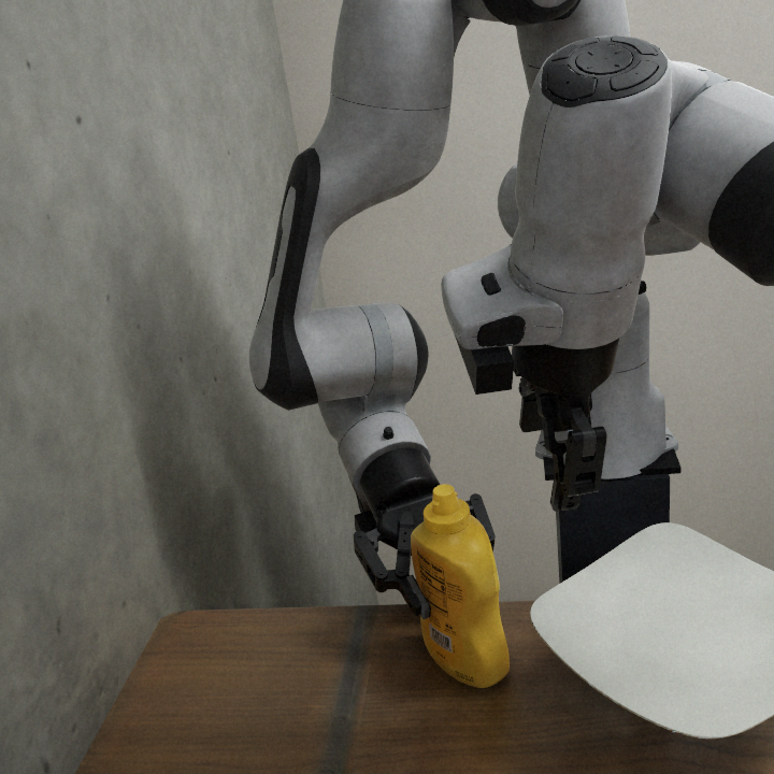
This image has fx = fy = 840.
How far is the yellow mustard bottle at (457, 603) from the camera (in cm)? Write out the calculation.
Actual size ≈ 6.2 cm
Edges: (431, 607), (498, 598)
Size in pixels = √((498 − 431)² + (607 − 598)²) = 68 px
Distance from the camera = focal length × actual size ÷ size in pixels = 840 × 6.2 ÷ 68 = 76.6 cm
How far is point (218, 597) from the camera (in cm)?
106.6
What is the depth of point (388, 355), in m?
0.850
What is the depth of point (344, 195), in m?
0.752
